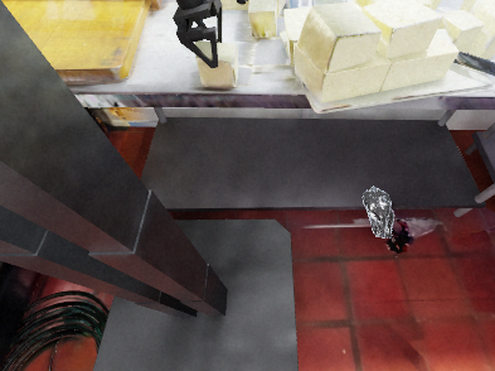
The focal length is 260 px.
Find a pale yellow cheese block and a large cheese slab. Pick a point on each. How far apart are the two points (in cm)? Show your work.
Pale yellow cheese block: at (213, 78), depth ≈ 54.6 cm
Large cheese slab: at (421, 61), depth ≈ 53.0 cm
Gap across the image ≈ 43.2 cm
Depth gap = 54.6 − 53.0 = 1.6 cm
Straight-line distance = √(gap across the image² + depth gap²) = √(43.2² + 1.6²) = 43.2 cm
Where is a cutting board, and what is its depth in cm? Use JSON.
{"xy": [464, 76], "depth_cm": 61.3}
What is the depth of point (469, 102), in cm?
60.6
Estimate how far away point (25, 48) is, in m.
0.15
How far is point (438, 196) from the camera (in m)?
1.25
